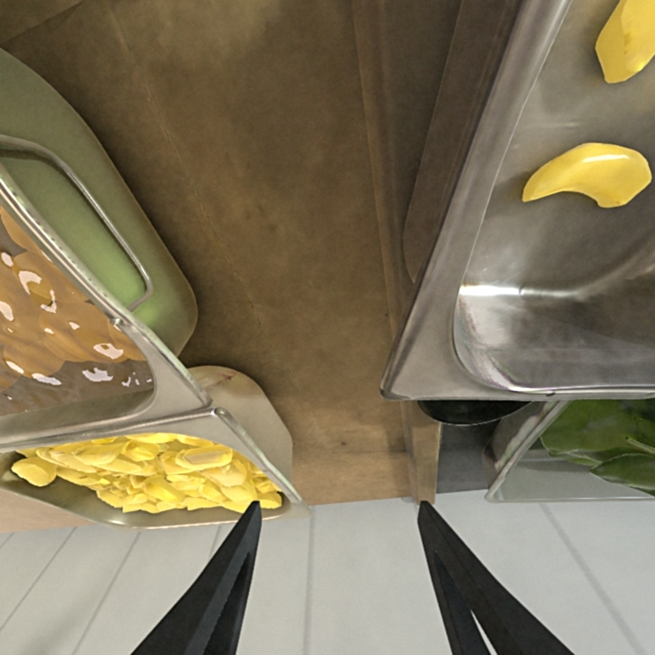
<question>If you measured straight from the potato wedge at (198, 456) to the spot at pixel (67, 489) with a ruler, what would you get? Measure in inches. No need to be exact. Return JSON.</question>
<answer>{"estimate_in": 10}</answer>
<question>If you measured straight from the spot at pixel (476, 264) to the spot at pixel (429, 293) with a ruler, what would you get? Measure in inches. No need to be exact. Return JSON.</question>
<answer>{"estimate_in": 5}</answer>
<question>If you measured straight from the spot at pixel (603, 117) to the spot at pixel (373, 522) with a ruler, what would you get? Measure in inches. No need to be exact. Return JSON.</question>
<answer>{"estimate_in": 27}</answer>
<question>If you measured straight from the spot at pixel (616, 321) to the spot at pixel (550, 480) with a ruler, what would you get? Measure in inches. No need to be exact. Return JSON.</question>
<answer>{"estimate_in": 14}</answer>
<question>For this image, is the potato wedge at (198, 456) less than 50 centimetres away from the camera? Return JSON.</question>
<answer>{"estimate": true}</answer>
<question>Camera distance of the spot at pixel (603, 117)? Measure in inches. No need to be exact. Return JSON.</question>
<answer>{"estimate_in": 5}</answer>
